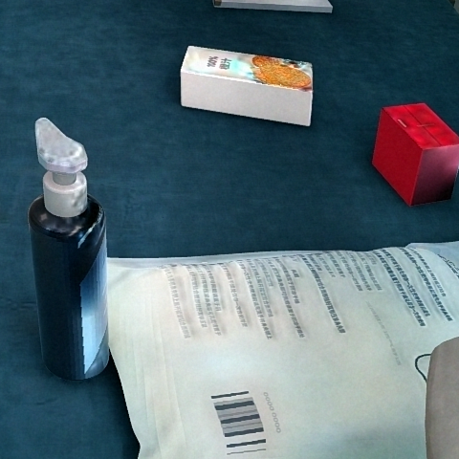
Please work out how wide the dark pump bottle at (72,322) is. No need to be exact.
Answer:
Roughly 2 inches.
